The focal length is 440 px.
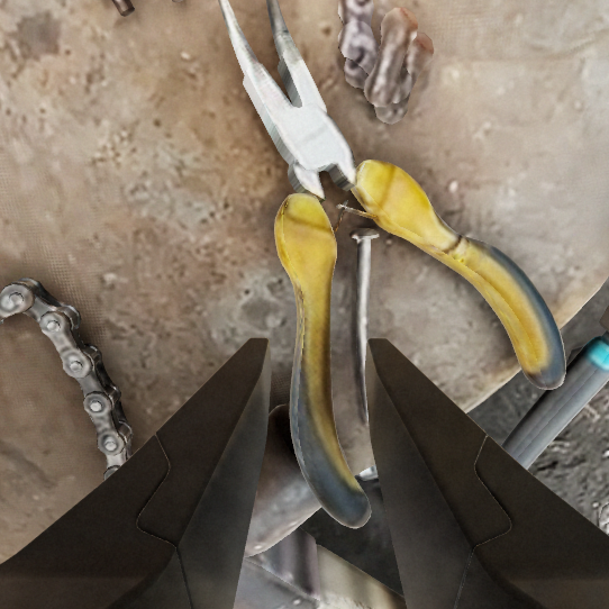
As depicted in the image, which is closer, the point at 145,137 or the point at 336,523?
the point at 145,137

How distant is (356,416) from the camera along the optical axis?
0.139 metres

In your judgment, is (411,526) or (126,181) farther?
(126,181)

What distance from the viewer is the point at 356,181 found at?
0.340ft

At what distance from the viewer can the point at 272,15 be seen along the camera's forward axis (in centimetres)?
9.9

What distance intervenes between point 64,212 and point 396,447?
105 millimetres

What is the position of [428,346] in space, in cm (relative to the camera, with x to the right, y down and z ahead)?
(3.7, 1.2, 13.1)

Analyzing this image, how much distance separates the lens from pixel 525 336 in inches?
4.58

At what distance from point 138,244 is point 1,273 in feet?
0.133

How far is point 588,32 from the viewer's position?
0.103 metres

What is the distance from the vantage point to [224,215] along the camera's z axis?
0.119 m

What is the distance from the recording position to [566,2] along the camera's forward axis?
3.97 inches

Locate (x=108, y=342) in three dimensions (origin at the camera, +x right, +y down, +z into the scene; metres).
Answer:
(-0.058, 0.011, 0.132)

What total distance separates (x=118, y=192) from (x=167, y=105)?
27 millimetres

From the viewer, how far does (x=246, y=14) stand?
0.103m

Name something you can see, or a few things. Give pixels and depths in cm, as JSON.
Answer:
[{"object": "silver bicycle chain", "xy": [105, 400], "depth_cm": 13.1}, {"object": "yellow handled pliers", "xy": [405, 198], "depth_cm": 10.4}, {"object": "long nail", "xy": [362, 248], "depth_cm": 11.5}]

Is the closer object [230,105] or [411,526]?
[411,526]

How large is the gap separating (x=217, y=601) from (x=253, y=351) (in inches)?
1.57
